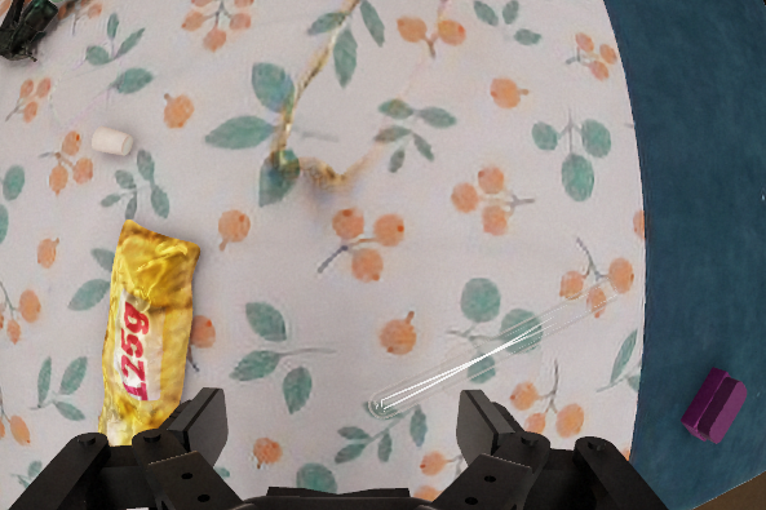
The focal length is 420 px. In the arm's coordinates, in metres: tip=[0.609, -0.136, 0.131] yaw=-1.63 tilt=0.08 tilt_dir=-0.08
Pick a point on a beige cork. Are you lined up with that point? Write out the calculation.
Beige cork: at (123, 143)
Spot straight below the gripper: (344, 341)
Gap right in the image ≈ -0.157 m
Gap up in the image ≈ 0.141 m
Image right, in the arm's axes = (cos(yaw), sin(yaw)) = (cos(-1.63), sin(-1.63)) = (-0.059, -0.998)
Image up, in the arm's axes = (-sin(yaw), cos(yaw)) = (0.998, -0.059)
Move = gap right × image right + gap up × image up = -0.157 × (-0.059, -0.998) + 0.141 × (0.998, -0.059) = (0.150, 0.148) m
Goal = tip + move = (0.609, -0.136) + (0.150, 0.148) = (0.759, 0.012) m
Distance to move = √(0.150² + 0.148²) = 0.211 m
Lined up (within 0.02 m)? 0.211 ≥ 0.02, so no
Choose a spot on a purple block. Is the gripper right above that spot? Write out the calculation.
Purple block: at (702, 424)
Spot straight below the gripper: (344, 341)
Gap right in the image ≈ 0.318 m
Gap up in the image ≈ -0.075 m
Image right, in the arm's axes = (cos(yaw), sin(yaw)) = (cos(-1.63), sin(-1.63)) = (-0.059, -0.998)
Image up, in the arm's axes = (-sin(yaw), cos(yaw)) = (0.998, -0.059)
Move = gap right × image right + gap up × image up = 0.318 × (-0.059, -0.998) + (-0.075) × (0.998, -0.059) = (-0.094, -0.313) m
Goal = tip + move = (0.609, -0.136) + (-0.094, -0.313) = (0.515, -0.449) m
Distance to move = √((-0.094)² + (-0.313)²) = 0.327 m
Lined up (within 0.02 m)? 0.327 ≥ 0.02, so no
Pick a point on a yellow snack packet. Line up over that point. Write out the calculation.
Yellow snack packet: at (168, 265)
Spot straight below the gripper: (344, 341)
Gap right in the image ≈ -0.115 m
Gap up in the image ≈ 0.053 m
Image right, in the arm's axes = (cos(yaw), sin(yaw)) = (cos(-1.63), sin(-1.63)) = (-0.059, -0.998)
Image up, in the arm's axes = (-sin(yaw), cos(yaw)) = (0.998, -0.059)
Move = gap right × image right + gap up × image up = -0.115 × (-0.059, -0.998) + 0.053 × (0.998, -0.059) = (0.060, 0.112) m
Goal = tip + move = (0.609, -0.136) + (0.060, 0.112) = (0.669, -0.024) m
Distance to move = √(0.060² + 0.112²) = 0.127 m
Lined up before moving (within 0.02 m)? 0.127 ≥ 0.02, so no
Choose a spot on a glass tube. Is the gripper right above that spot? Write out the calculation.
Glass tube: at (394, 398)
Spot straight below the gripper: (344, 341)
Gap right in the image ≈ 0.033 m
Gap up in the image ≈ -0.033 m
Image right, in the arm's axes = (cos(yaw), sin(yaw)) = (cos(-1.63), sin(-1.63)) = (-0.059, -0.998)
Image up, in the arm's axes = (-sin(yaw), cos(yaw)) = (0.998, -0.059)
Move = gap right × image right + gap up × image up = 0.033 × (-0.059, -0.998) + (-0.033) × (0.998, -0.059) = (-0.035, -0.031) m
Goal = tip + move = (0.609, -0.136) + (-0.035, -0.031) = (0.574, -0.167) m
Distance to move = √((-0.035)² + (-0.031)²) = 0.047 m
Lined up (within 0.02 m)? 0.047 ≥ 0.02, so no
